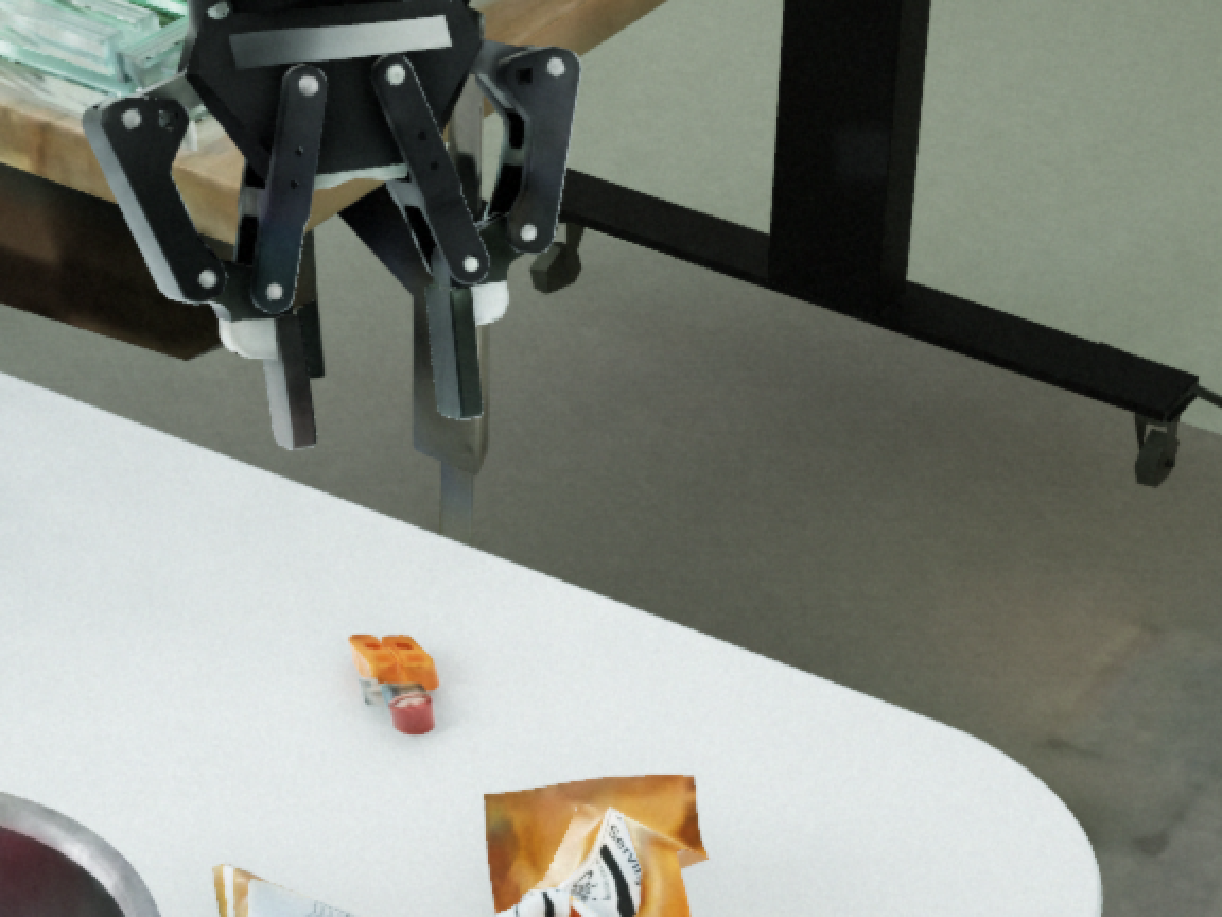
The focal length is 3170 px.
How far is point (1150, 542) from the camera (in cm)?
242.6
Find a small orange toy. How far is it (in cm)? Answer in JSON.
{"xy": [393, 667], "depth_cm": 91.6}
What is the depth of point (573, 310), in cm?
267.0
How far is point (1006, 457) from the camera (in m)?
2.52
